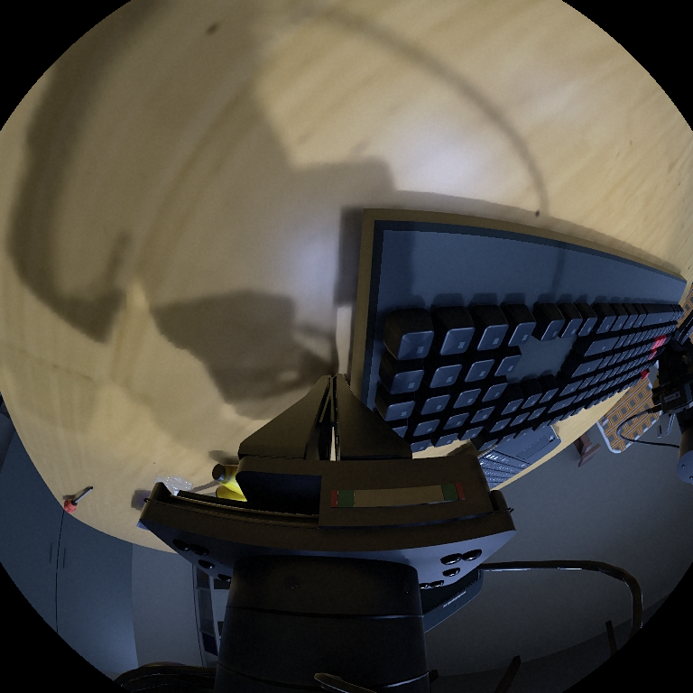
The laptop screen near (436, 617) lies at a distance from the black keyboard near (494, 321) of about 40.6 cm.
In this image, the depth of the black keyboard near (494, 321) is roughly 10.7 cm.
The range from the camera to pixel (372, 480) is 6.6 cm.
